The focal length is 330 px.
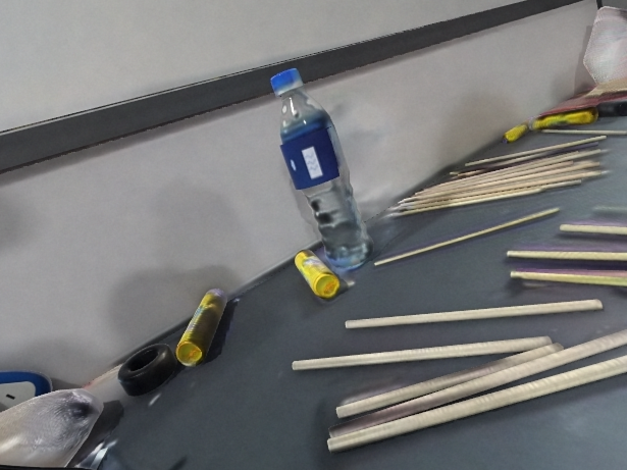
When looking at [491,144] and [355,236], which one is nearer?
[355,236]

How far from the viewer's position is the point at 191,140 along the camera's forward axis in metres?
0.404

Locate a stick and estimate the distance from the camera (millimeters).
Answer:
(533, 388), 182 millimeters

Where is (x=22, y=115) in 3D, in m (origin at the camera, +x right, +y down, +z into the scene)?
(-0.296, -0.121, 0.312)

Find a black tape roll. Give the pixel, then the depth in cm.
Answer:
(160, 362), 29.5 cm

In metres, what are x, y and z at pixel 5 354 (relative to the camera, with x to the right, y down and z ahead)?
(-0.307, 0.119, 0.303)

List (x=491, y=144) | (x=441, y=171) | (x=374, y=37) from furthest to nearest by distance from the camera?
(x=491, y=144) > (x=441, y=171) > (x=374, y=37)

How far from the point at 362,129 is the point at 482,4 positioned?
45.2cm

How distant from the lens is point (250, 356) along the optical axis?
11.67 inches

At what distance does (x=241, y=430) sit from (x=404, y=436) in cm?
10.6

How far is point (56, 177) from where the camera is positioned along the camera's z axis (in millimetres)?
328

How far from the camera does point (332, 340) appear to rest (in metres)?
0.283

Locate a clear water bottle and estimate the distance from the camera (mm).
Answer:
(317, 157), 356 mm

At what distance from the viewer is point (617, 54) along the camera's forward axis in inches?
35.44

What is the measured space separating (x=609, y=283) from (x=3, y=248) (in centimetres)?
51.3

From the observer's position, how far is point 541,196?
1.394 feet

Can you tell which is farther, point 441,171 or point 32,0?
point 441,171

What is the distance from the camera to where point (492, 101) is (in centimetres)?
75.1

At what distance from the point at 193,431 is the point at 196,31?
1.435 ft

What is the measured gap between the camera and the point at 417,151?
62.3 cm
